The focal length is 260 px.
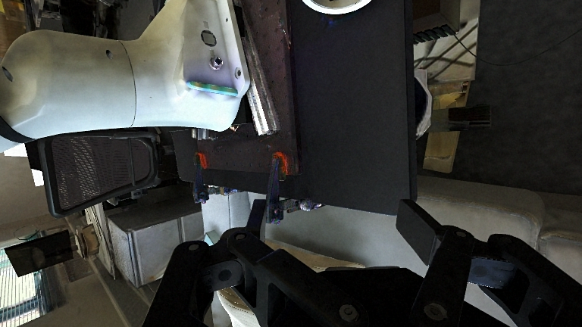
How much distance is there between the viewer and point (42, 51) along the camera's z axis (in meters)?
0.249

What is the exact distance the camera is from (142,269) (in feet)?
5.531

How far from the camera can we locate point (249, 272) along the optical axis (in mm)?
105

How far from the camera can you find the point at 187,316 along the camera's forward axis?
0.075m

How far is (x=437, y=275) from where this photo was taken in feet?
0.285

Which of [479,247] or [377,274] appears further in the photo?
[479,247]

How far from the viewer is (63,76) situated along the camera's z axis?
256 millimetres

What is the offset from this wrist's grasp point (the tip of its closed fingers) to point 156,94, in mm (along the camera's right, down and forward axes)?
(-195, -114, 148)

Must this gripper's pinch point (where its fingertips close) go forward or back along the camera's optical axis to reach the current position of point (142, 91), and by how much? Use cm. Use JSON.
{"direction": "forward", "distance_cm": 13.5}

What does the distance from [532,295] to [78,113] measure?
1.254 feet

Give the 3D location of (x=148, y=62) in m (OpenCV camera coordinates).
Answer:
(-0.174, -0.124, 0.313)

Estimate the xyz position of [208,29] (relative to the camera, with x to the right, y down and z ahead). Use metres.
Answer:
(-0.118, -0.191, 0.362)

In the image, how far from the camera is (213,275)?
10.7cm

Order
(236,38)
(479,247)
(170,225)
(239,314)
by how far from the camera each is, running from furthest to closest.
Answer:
(170,225)
(239,314)
(236,38)
(479,247)

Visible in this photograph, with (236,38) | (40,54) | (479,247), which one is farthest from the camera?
(236,38)

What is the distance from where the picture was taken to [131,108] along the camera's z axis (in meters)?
0.310

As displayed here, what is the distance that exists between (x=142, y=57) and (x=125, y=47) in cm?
2.2

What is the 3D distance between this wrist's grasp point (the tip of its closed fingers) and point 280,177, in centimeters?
20.5

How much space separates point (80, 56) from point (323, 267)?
2.143 ft

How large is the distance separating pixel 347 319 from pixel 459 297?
3.7 centimetres

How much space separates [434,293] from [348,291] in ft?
0.086

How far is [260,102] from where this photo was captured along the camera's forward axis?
37.3 centimetres

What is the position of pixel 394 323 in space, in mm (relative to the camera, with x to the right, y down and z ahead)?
(31, 48, 76)

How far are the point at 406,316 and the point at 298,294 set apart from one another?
0.112 feet

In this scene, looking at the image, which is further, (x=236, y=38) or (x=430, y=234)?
(x=236, y=38)

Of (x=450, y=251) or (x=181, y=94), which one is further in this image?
(x=181, y=94)

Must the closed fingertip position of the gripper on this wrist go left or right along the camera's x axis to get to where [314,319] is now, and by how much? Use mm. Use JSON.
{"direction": "left", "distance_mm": 19}
